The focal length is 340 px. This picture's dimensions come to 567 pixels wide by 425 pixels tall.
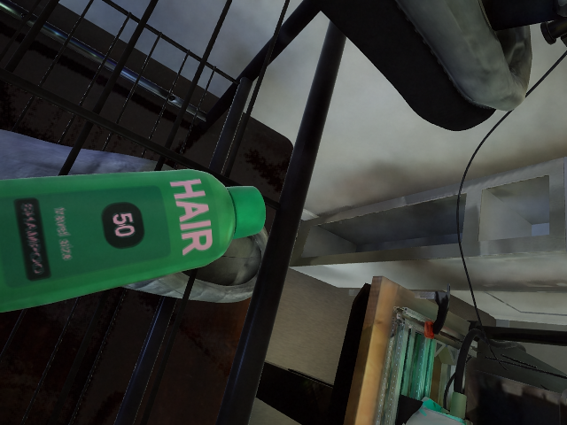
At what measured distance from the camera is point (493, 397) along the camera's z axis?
0.794 m

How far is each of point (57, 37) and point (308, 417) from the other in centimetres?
83.1

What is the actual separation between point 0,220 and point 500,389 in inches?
39.37

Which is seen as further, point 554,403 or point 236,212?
point 554,403

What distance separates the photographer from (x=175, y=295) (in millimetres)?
262

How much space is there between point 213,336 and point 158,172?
1.266 feet

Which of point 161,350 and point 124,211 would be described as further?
point 161,350

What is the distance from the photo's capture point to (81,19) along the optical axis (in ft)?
0.970

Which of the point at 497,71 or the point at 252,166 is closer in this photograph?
the point at 497,71

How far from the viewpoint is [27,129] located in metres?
0.384

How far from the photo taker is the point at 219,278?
11.88 inches

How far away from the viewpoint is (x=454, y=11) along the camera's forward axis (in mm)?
105

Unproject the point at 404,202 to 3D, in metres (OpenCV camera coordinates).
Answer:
(0.387, -0.033, 1.079)

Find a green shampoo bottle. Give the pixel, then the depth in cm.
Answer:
(116, 234), 10.8 cm

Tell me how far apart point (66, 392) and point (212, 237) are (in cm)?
7.2

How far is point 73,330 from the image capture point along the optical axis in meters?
0.377

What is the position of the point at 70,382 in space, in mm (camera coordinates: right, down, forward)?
(-74, 59, 117)

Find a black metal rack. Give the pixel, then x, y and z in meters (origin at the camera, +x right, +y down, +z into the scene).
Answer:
(300, 15), at (0.015, -0.169, 0.289)

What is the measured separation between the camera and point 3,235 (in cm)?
9.3
